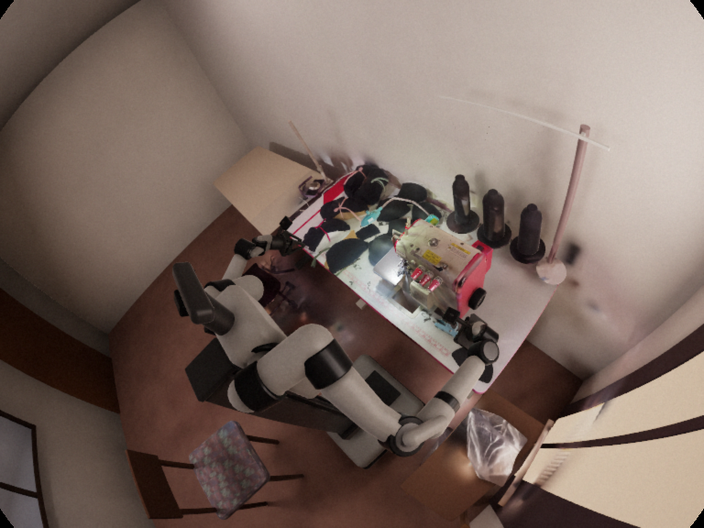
the black thread cone at x=500, y=235 depth estimate (inches): 36.2
depth gap the surface at x=285, y=297 vs the clear plastic bag at x=500, y=450 (inches): 47.5
the surface at x=421, y=228-to-surface at x=210, y=496 depth gap (inches): 6.4
estimated depth of the wooden stool at x=449, y=490 (inches): 32.9
nearest to cam (the surface at x=400, y=230|the surface at x=292, y=167): surface at x=400, y=230
